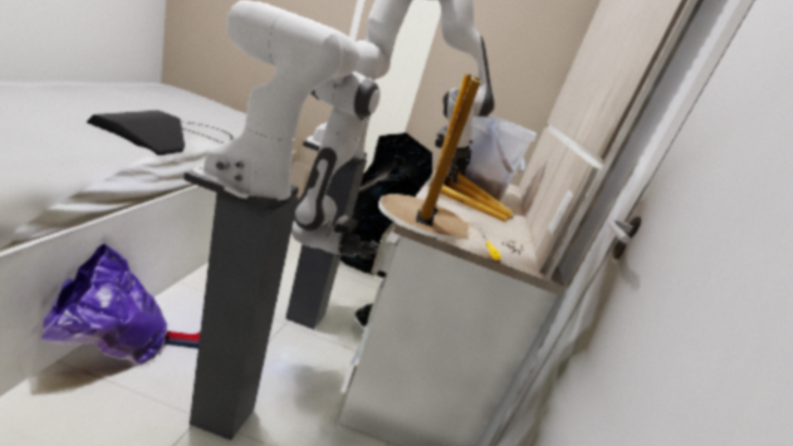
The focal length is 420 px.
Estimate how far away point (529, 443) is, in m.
0.983
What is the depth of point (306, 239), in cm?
139.7
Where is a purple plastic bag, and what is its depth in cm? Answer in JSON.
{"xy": [106, 309], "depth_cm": 129.5}
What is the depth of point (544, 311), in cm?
119.5
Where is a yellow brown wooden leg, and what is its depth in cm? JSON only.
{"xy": [464, 114], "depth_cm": 101.1}
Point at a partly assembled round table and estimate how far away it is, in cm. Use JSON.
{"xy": [397, 211], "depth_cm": 120.4}
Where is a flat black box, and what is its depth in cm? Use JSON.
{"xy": [157, 129], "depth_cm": 171.5}
